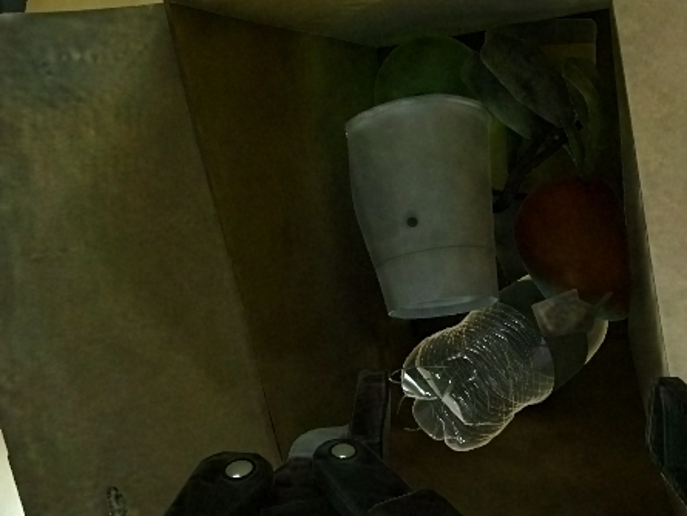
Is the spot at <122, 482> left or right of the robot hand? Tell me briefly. Left, as far as I can tell.
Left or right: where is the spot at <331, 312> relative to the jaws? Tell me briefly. Looks like left.
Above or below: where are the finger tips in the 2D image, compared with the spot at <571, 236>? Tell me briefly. The finger tips appear below the spot at <571, 236> in the 2D image.
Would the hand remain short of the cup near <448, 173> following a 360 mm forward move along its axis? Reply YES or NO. NO.
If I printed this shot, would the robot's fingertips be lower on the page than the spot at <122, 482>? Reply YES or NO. NO.
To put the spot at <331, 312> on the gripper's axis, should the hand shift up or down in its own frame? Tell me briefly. Go down.
